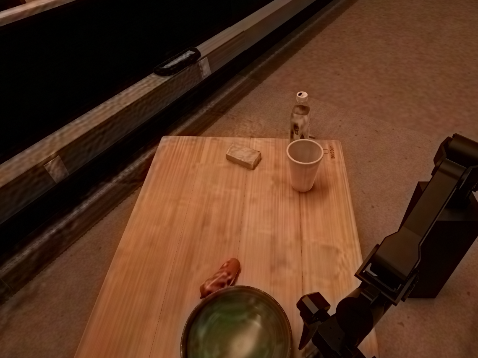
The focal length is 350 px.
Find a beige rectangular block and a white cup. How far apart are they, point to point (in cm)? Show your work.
Beige rectangular block: at (245, 160), depth: about 105.9 cm
White cup: at (306, 160), depth: about 100.4 cm
Gap across the image: about 17.6 cm
Depth gap = 105.9 - 100.4 = 5.5 cm
Distance = sqrt(gap across the image^2 + depth gap^2) = sqrt(17.6^2 + 5.5^2) = 18.4 cm
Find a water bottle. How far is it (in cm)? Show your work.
Pixel: (301, 118)
Edge pixels: (290, 121), (310, 123)
Apparent span = sqrt((310 - 290)^2 + (123 - 121)^2) = 20 px
Physical span: about 5.9 cm
Depth = focal length * physical span / apparent span = 350 * 5.9 / 20 = 103.2 cm
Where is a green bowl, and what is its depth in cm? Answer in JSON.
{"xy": [222, 335], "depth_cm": 70.6}
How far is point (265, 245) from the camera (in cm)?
87.1
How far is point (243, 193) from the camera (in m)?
0.995
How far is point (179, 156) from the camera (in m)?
1.110
